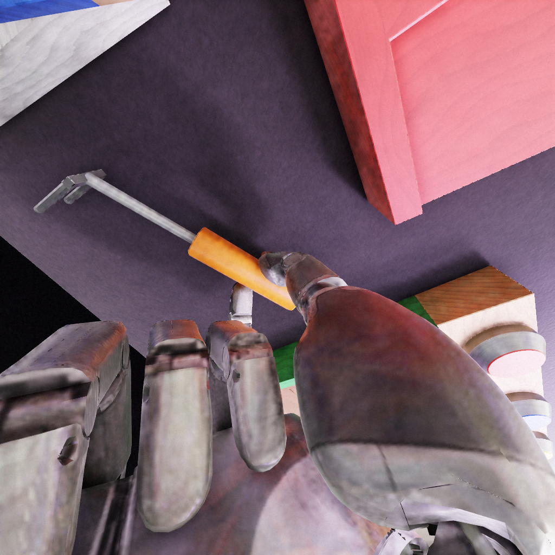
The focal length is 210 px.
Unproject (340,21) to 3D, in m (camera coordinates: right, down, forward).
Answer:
(0.019, -0.079, 0.064)

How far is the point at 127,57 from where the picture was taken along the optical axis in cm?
10.5

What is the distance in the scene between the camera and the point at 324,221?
143mm

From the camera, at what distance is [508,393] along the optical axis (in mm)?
180

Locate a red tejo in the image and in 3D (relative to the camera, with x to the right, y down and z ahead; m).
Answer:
[514,343], at (0.149, 0.042, 0.131)

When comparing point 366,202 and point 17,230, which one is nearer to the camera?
point 366,202

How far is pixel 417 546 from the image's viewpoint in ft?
0.128

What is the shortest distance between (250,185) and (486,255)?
173mm

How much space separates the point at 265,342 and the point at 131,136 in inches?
5.69

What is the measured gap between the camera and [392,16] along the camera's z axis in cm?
6.2

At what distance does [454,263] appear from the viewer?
0.153 m

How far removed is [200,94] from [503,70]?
0.128m

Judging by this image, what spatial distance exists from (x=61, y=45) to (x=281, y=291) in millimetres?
154

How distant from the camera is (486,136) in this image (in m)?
0.083

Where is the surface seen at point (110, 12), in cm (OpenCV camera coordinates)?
(-6.9, -10.9, 8.5)

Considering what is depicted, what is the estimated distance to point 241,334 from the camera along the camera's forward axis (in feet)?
0.223

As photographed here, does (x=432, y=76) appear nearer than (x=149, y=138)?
Yes

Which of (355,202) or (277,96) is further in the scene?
(355,202)
